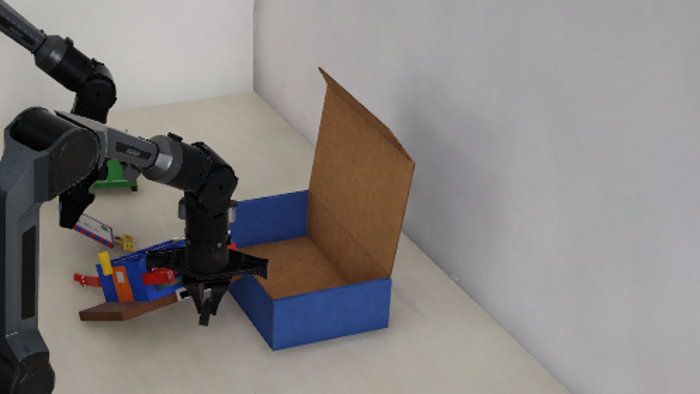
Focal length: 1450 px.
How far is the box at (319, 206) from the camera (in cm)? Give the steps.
True span: about 40.5 cm
Edge pixels: (297, 346), (340, 85)
Span in the image = sqrt((340 - 297)^2 + (346 - 85)^2) = 265 px
Depth = focal length * true span / span in the image = 1450 * 40.5 / 265 = 221.6 cm
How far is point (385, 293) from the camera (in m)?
2.09
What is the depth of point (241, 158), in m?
2.61
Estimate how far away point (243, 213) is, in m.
2.29
